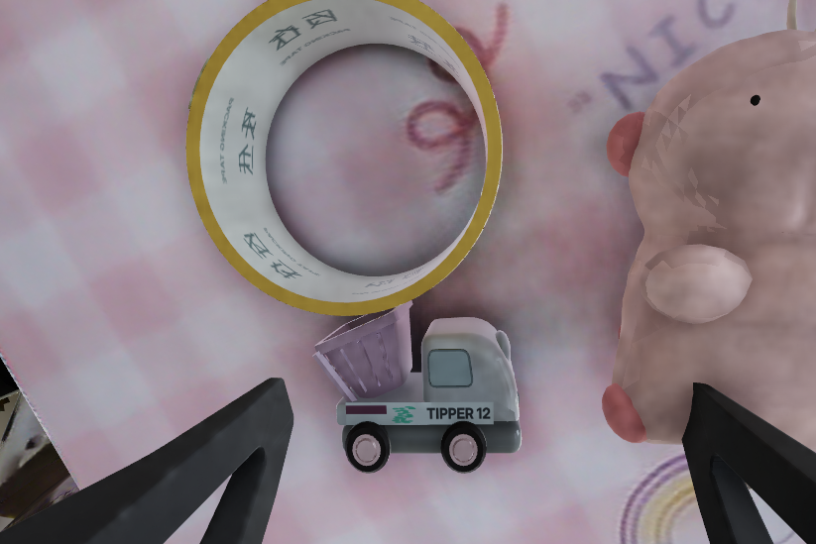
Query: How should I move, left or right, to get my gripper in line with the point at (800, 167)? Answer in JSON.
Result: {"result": "right"}
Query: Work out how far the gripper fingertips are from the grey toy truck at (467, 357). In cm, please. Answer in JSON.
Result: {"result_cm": 3.1}
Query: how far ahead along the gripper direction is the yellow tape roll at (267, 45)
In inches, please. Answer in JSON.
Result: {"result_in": 2.5}
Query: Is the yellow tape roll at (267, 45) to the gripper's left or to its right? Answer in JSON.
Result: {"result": "left"}
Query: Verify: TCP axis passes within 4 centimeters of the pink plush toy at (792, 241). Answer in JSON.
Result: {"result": false}
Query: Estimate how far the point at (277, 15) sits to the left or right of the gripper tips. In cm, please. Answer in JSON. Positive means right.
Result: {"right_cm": -5.3}
